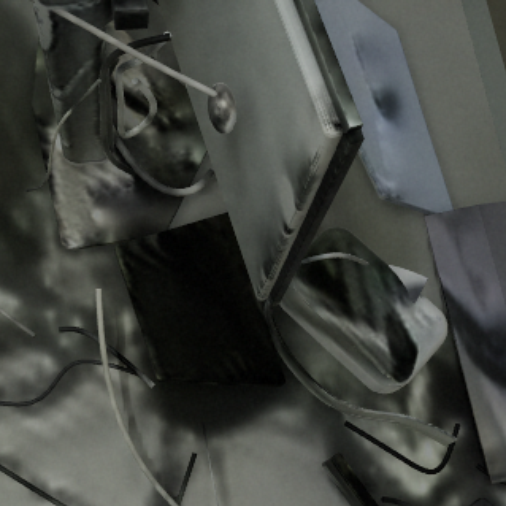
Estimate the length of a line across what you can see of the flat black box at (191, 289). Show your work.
Physical size ≈ 18.1 cm
Endpoints: (171, 228), (223, 385)
Size in the image = √((223 − 171)² + (385 − 228)²) = 165 px
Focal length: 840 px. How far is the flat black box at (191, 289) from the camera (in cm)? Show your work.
Distance from the camera = focal length × physical size / size in the image = 840 × 18.1 / 165 = 92.1 cm
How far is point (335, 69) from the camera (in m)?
0.508
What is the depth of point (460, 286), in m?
0.933
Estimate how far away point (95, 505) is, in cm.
84.0
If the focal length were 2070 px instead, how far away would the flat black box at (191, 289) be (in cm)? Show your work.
Distance from the camera = focal length × physical size / size in the image = 2070 × 18.1 / 165 = 227.1 cm
